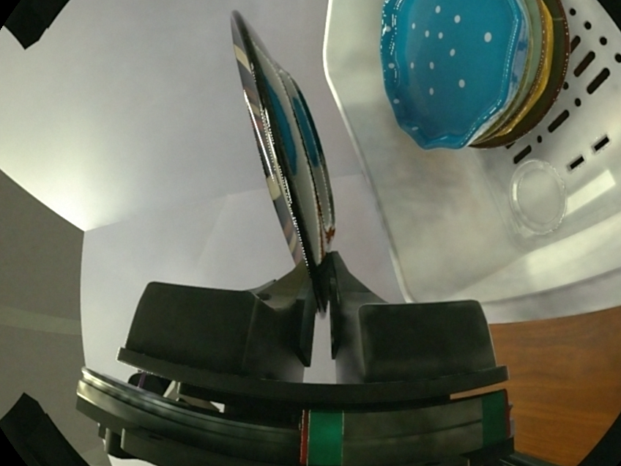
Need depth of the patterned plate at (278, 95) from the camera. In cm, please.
8.3 centimeters.
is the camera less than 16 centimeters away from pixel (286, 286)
Yep.
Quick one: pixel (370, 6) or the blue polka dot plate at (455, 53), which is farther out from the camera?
Pixel (370, 6).
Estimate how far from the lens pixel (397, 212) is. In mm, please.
237 millimeters.
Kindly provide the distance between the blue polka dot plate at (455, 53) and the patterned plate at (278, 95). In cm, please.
16.1 centimeters.
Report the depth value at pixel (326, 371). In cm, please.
57.1 centimeters.
